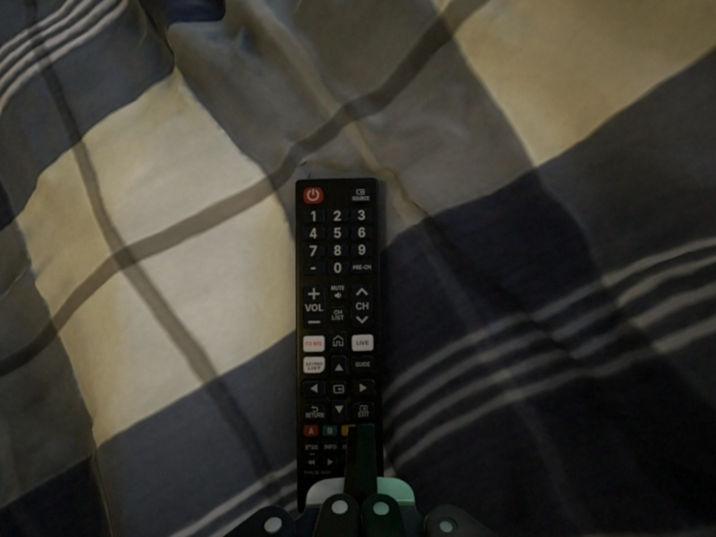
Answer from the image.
1. How far is point (x=54, y=219) beyond point (x=382, y=25) as seen from the camera (cm)?
approximately 4.9 centimetres
2. How far off is point (x=159, y=221) from whoever took this picture (cm)?
approximately 20.2 centimetres
3. What is the depth value of point (x=119, y=380) (cm)?
approximately 20.0 centimetres
4. distance camera point (x=45, y=60)
Answer in cm.
approximately 22.9 centimetres
5. What's the extra depth of point (x=138, y=22) beyond point (x=294, y=38) (cm)?
approximately 3.2 centimetres
